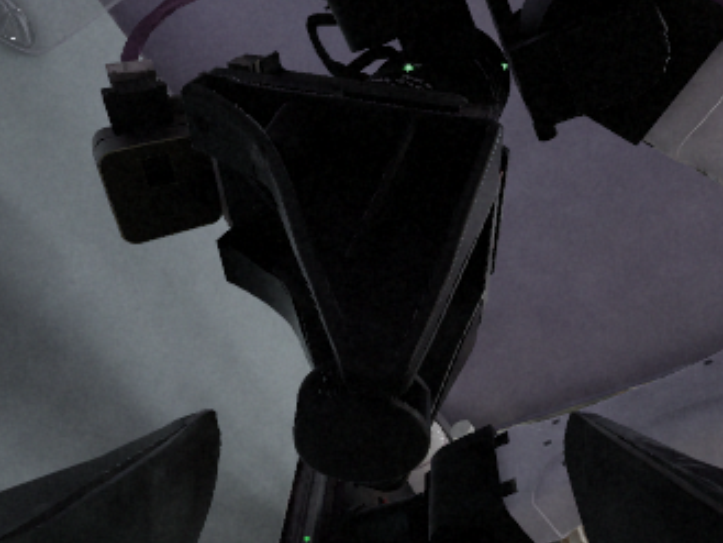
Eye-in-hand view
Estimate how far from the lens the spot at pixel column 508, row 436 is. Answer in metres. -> ~0.395 metres
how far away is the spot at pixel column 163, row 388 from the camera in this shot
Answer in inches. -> ~14.3 inches
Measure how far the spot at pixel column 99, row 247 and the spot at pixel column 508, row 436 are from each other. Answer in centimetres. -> ~29.8 centimetres
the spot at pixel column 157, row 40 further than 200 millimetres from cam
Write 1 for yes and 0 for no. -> 1
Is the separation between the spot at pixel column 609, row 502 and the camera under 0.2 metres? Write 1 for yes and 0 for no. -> 1
